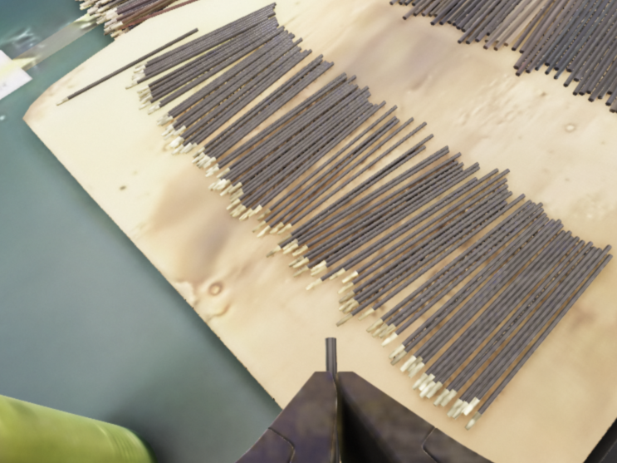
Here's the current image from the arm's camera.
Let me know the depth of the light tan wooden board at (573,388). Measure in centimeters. 23.2 cm
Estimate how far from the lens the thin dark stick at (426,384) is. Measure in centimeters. 23.7 cm
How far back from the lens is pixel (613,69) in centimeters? 32.9 cm
